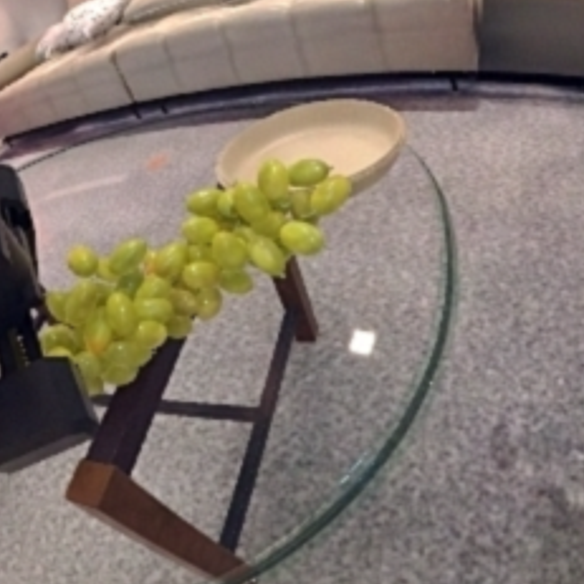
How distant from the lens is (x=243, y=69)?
1.56 m

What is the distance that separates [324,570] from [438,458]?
0.22 m

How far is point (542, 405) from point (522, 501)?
15.1 cm

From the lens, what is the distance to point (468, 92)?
4.406 feet

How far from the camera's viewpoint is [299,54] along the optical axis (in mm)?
1436

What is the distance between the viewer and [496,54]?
4.292 ft

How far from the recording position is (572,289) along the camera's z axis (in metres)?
0.73

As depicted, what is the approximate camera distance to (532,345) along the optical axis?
0.69m

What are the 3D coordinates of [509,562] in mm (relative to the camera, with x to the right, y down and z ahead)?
(282, 330, 474)

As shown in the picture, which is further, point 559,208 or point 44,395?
point 559,208

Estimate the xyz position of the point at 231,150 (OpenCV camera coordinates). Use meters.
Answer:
(-0.063, -0.153, 0.485)

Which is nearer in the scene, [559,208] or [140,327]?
[140,327]

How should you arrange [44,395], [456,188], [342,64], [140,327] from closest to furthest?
[44,395] < [140,327] < [456,188] < [342,64]

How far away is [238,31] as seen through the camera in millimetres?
1435

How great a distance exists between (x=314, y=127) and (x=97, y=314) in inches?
13.47

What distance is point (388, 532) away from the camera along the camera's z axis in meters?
0.55

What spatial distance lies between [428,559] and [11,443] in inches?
20.66
